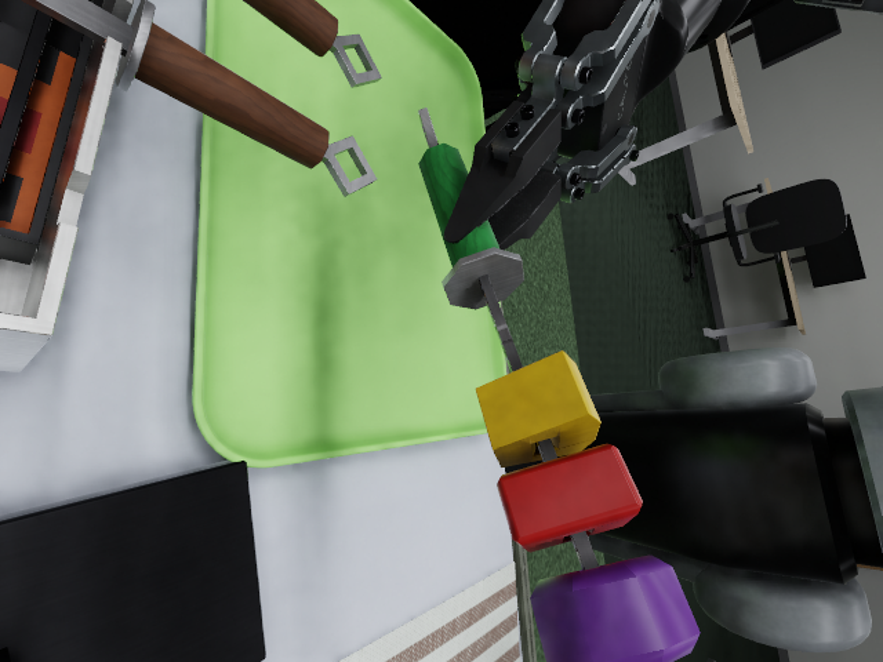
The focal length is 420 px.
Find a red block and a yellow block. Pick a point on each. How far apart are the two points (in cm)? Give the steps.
Red block: at (558, 488), depth ~ 9.7 cm
Yellow block: at (530, 389), depth ~ 11.1 cm
Offset across the image ~ 2.1 cm
Depth offset = 11.1 - 9.7 = 1.4 cm
Distance = sqrt(offset across the image**2 + depth offset**2) = sqrt(2.1**2 + 1.4**2) = 2.5 cm
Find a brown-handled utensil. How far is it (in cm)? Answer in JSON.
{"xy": [162, 50], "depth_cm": 13.6}
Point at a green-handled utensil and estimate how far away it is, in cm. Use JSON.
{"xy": [472, 284], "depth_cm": 14.7}
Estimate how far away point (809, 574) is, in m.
0.367
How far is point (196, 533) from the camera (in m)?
0.184
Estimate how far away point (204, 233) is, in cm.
20.9
